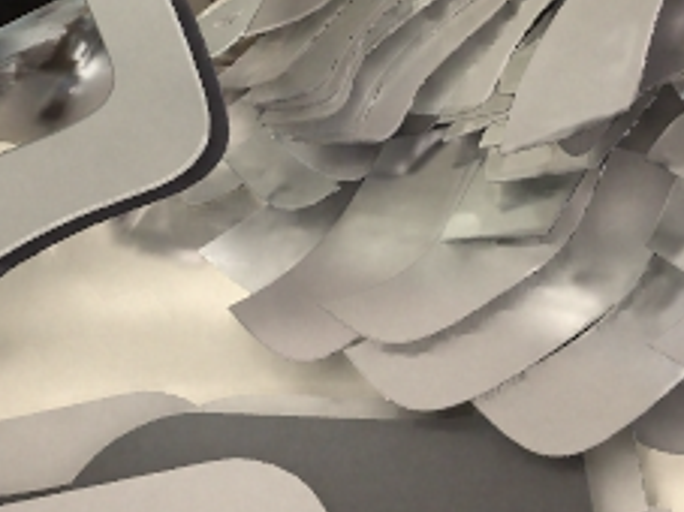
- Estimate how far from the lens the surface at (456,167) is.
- 72.1 centimetres
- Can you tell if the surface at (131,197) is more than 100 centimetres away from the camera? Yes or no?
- no
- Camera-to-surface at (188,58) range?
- 68.0 centimetres
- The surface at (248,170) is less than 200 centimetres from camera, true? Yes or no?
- yes
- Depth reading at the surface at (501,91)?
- 70.1 centimetres
